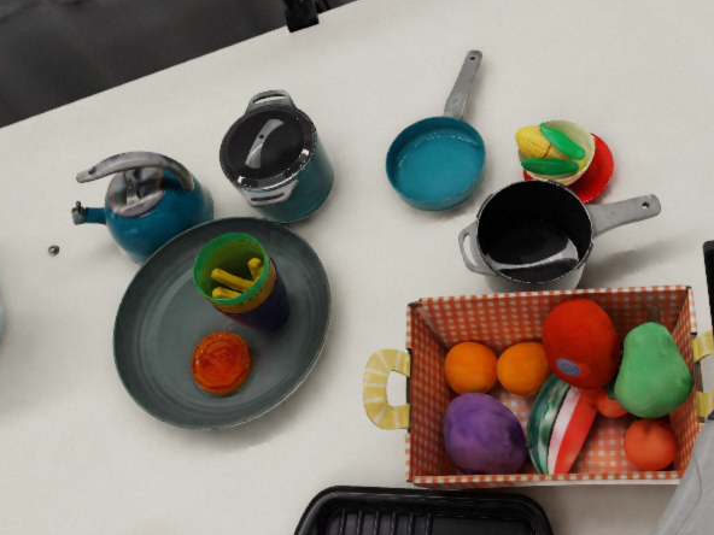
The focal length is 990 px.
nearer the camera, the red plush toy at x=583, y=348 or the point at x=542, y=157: The red plush toy at x=583, y=348
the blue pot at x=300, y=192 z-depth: 110.5 centimeters
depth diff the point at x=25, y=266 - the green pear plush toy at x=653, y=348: 39.1 centimeters
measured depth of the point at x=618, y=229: 103.9 centimeters
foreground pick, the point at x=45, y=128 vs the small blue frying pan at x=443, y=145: The small blue frying pan at x=443, y=145
